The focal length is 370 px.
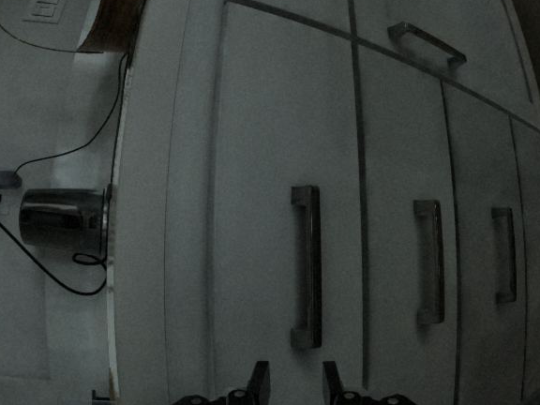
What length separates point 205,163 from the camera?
330 millimetres

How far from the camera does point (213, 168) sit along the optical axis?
12.40 inches

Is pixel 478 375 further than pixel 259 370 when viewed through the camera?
Yes

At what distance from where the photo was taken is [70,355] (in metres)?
0.728

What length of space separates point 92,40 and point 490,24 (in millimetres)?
792

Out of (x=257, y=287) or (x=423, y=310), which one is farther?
(x=423, y=310)

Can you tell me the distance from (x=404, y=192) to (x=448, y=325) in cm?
18.2

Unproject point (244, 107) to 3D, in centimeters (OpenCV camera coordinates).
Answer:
(-2.4, -8.7, 33.2)

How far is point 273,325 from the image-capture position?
31.1 cm

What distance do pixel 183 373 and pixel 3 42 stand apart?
3.265ft

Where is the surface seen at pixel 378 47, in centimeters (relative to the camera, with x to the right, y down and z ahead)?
(13.6, -20.1, 43.5)

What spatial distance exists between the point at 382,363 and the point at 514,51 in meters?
0.749

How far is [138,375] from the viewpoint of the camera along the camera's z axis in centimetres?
23.9

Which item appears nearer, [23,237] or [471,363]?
[471,363]

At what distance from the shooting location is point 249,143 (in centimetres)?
32.9

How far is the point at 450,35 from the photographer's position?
1.759 ft

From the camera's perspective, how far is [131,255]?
0.253 meters
